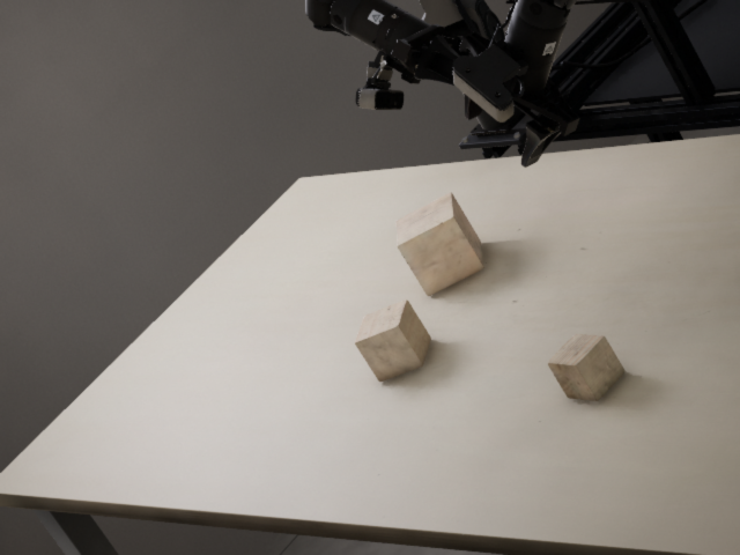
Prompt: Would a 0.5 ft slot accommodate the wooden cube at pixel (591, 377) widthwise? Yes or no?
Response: Yes

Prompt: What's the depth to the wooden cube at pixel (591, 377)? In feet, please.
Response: The wooden cube at pixel (591, 377) sits about 7.8 ft away.

